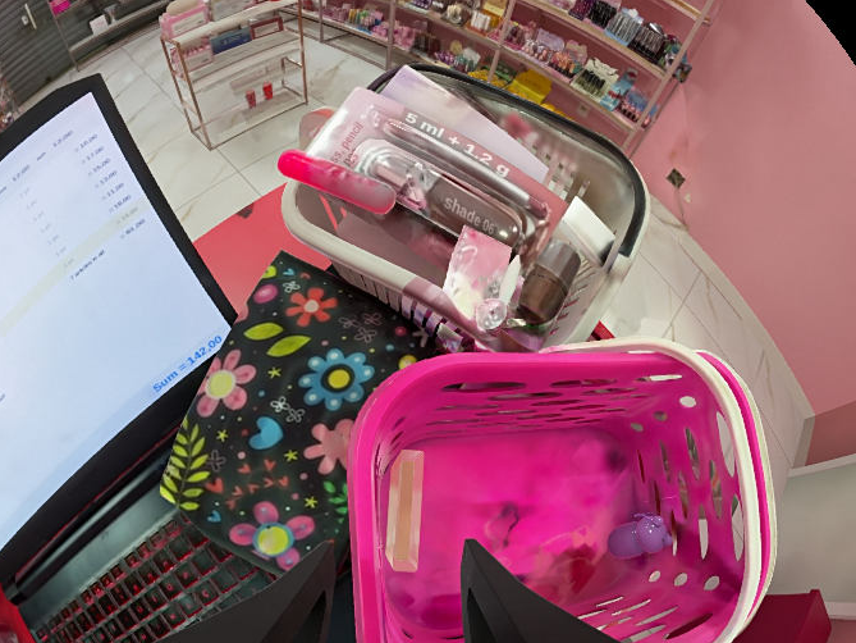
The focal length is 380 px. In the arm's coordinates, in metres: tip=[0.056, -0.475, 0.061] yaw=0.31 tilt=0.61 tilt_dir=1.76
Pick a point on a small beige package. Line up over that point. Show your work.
Small beige package: at (407, 561)
Where the gripper would land: (382, 523)
Gap right in the image ≈ 0.010 m
Gap up in the image ≈ -0.014 m
Image right, in the arm's axes = (cos(yaw), sin(yaw)) = (cos(0.31), sin(0.31)) = (0.952, 0.305)
Image up, in the arm's axes = (-sin(yaw), cos(yaw)) = (-0.305, 0.952)
Move = gap right × image right + gap up × image up = 0.010 × (0.952, 0.305) + (-0.014) × (-0.305, 0.952) = (0.014, -0.010) m
Goal = tip + move = (0.056, -0.475) + (0.014, -0.010) = (0.070, -0.485) m
Distance to move = √(0.014² + (-0.010)²) = 0.017 m
Lined up to begin with (within 0.02 m)? 0.017 < 0.02, so yes
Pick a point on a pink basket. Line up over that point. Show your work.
Pink basket: at (504, 487)
Where the gripper would land: (382, 523)
Gap right in the image ≈ 0.087 m
Gap up in the image ≈ 0.025 m
Image right, in the arm's axes = (cos(yaw), sin(yaw)) = (cos(0.31), sin(0.31)) = (0.952, 0.305)
Image up, in the arm's axes = (-sin(yaw), cos(yaw)) = (-0.305, 0.952)
Move = gap right × image right + gap up × image up = 0.087 × (0.952, 0.305) + 0.025 × (-0.305, 0.952) = (0.075, 0.050) m
Goal = tip + move = (0.056, -0.475) + (0.075, 0.050) = (0.131, -0.425) m
Distance to move = √(0.075² + 0.050²) = 0.090 m
Lined up to begin with (within 0.02 m)? 0.090 ≥ 0.02, so no
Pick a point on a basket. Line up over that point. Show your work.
Basket: at (640, 215)
Where the gripper would land: (382, 523)
Gap right in the image ≈ 0.132 m
Gap up in the image ≈ 0.158 m
Image right, in the arm's axes = (cos(yaw), sin(yaw)) = (cos(0.31), sin(0.31)) = (0.952, 0.305)
Image up, in the arm's axes = (-sin(yaw), cos(yaw)) = (-0.305, 0.952)
Move = gap right × image right + gap up × image up = 0.132 × (0.952, 0.305) + 0.158 × (-0.305, 0.952) = (0.077, 0.191) m
Goal = tip + move = (0.056, -0.475) + (0.077, 0.191) = (0.133, -0.284) m
Distance to move = √(0.077² + 0.191²) = 0.206 m
Lined up to begin with (within 0.02 m)? 0.206 ≥ 0.02, so no
